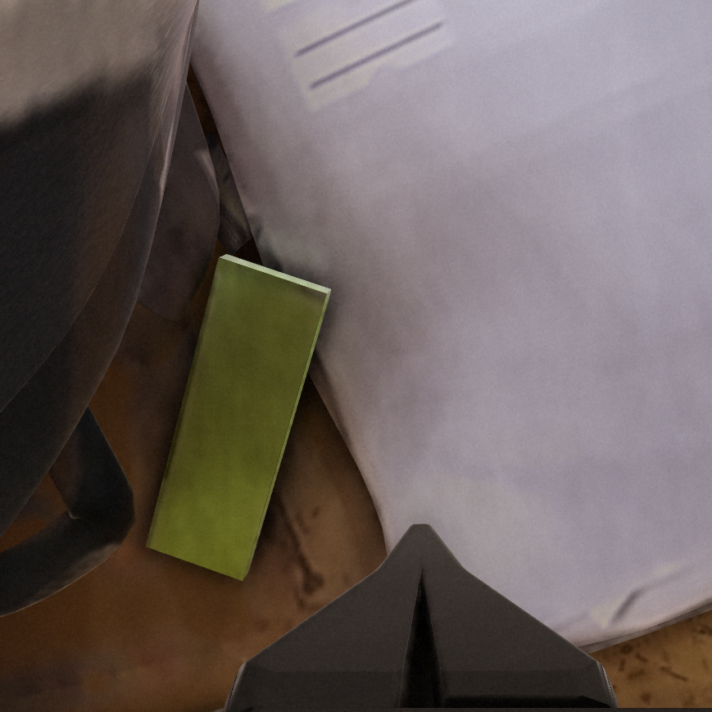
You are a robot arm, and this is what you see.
How far is the fingertip position from pixel (598,460)? Roughly is fine.
Approx. 2 in
